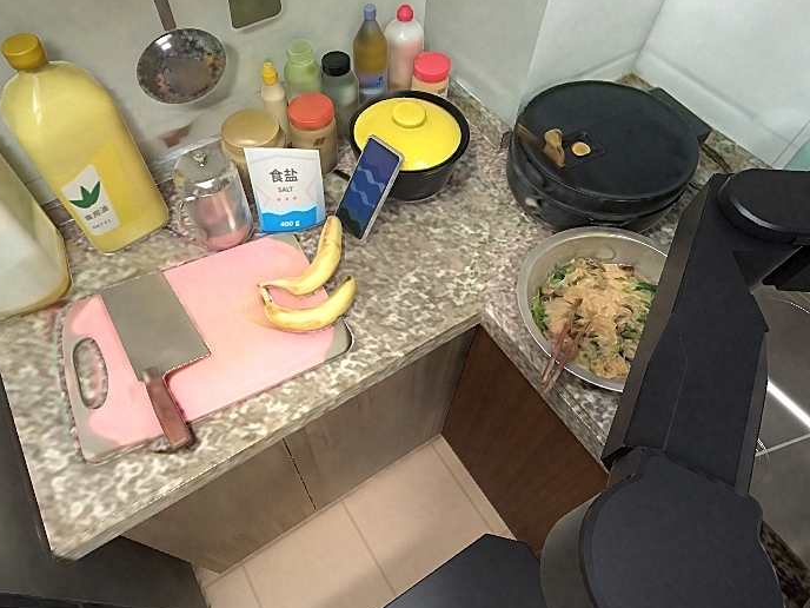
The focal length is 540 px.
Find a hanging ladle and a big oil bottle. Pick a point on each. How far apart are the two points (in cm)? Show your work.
Hanging ladle: at (164, 70), depth: about 86.5 cm
Big oil bottle: at (92, 126), depth: about 75.9 cm
Gap across the image: about 14.0 cm
Depth gap = 86.5 - 75.9 = 10.6 cm
Distance = sqrt(gap across the image^2 + depth gap^2) = sqrt(14.0^2 + 10.6^2) = 17.6 cm
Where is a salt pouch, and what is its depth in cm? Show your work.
Position in the image: (296, 190)
Opposite edges: (253, 191), (322, 183)
Size in pixels = sqrt((322 - 253)^2 + (191 - 183)^2) = 69 px
Physical size: about 11.9 cm
Distance = focal length * physical size / size in pixels = 540 * 11.9 / 69 = 93.1 cm
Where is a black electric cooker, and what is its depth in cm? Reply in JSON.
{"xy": [651, 144], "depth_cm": 88.0}
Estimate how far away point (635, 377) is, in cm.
46.9
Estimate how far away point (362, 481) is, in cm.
145.2
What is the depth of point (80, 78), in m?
0.74
